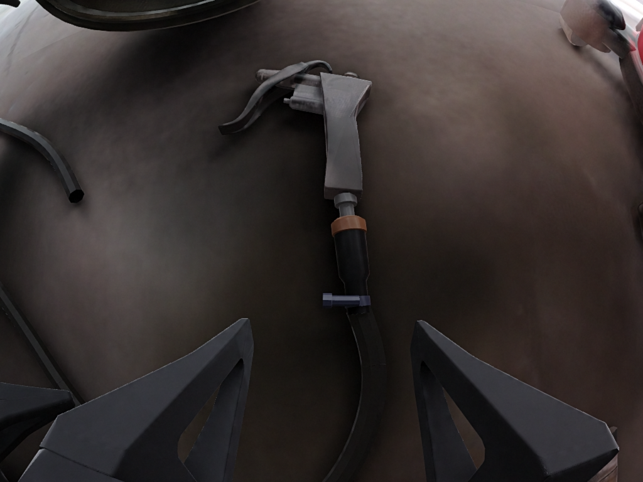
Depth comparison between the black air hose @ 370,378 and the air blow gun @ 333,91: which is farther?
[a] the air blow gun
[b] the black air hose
a
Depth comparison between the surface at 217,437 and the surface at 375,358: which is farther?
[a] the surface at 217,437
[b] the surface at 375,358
b
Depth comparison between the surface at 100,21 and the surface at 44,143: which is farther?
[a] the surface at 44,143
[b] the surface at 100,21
a
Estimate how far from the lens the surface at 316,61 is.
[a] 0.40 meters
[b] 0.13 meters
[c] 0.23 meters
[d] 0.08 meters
c
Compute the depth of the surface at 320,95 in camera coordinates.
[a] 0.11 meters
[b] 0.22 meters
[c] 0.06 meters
b
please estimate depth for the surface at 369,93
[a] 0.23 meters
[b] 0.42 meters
a
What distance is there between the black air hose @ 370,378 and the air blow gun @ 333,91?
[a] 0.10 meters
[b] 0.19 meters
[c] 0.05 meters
b
